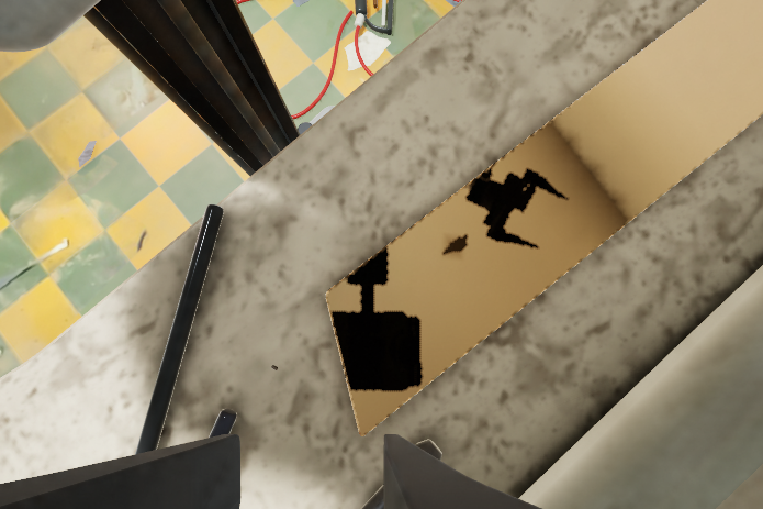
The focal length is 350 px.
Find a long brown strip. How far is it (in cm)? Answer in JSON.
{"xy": [686, 100], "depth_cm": 16.4}
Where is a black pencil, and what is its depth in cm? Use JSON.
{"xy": [158, 421], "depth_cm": 14.8}
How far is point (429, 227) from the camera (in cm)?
15.8
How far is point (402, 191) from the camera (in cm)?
16.5
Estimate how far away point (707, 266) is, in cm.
16.1
